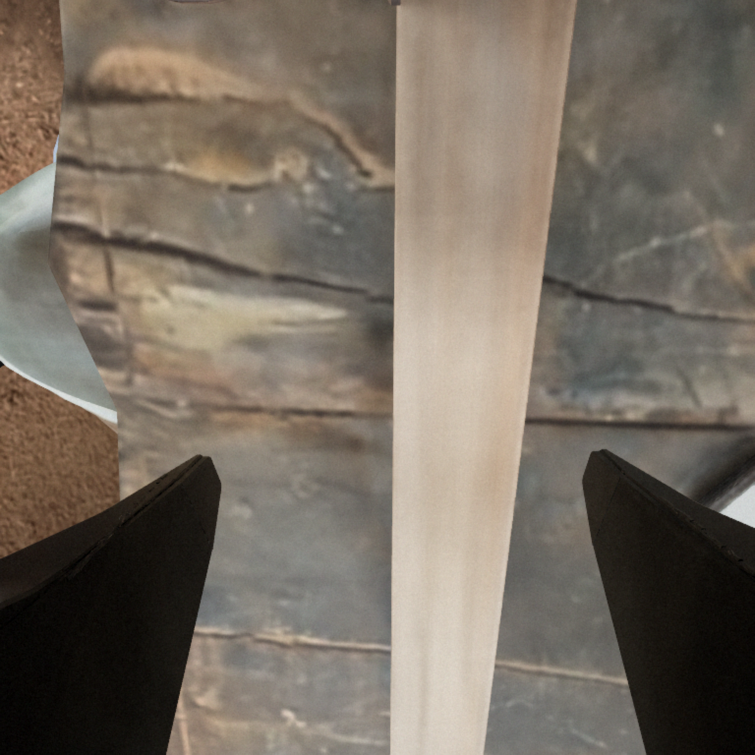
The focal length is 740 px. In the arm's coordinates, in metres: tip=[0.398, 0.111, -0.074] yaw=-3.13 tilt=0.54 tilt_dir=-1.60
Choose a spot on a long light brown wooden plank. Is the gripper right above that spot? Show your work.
Long light brown wooden plank: pixel (451, 314)
Where the gripper would land: (396, 417)
Offset right in the image ~ 0.011 m
Offset up in the image ~ 0.025 m
Image right, in the arm's axes = (cos(yaw), sin(yaw)) = (cos(-3.13), sin(-3.13)) = (-1.000, -0.012)
Image up, in the arm's axes = (-sin(yaw), cos(yaw)) = (0.012, -1.000)
Move = offset right * image right + offset up * image up = 0.011 * (-1.000, -0.012) + 0.025 * (0.012, -1.000) = (-0.011, -0.025) m
Target = tip + move = (0.398, 0.111) + (-0.011, -0.025) = (0.387, 0.086) m
Distance to move = sqrt((-0.011)**2 + (-0.025)**2) = 0.027 m
Lined up (within 0.02 m)? 0.027 >= 0.02, so no
